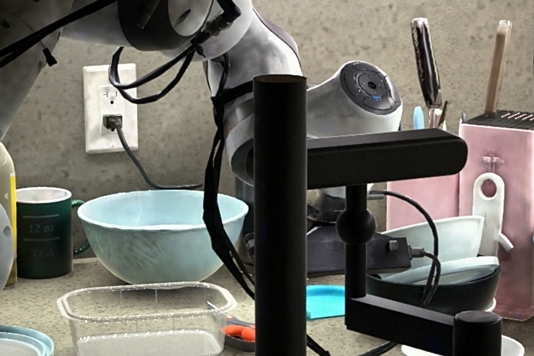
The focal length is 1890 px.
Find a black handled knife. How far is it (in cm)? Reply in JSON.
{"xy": [421, 46], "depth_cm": 239.9}
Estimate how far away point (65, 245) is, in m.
2.468
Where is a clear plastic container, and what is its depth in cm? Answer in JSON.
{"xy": [135, 314], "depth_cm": 221.4}
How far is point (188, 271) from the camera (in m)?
2.373
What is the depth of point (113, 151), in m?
2.544
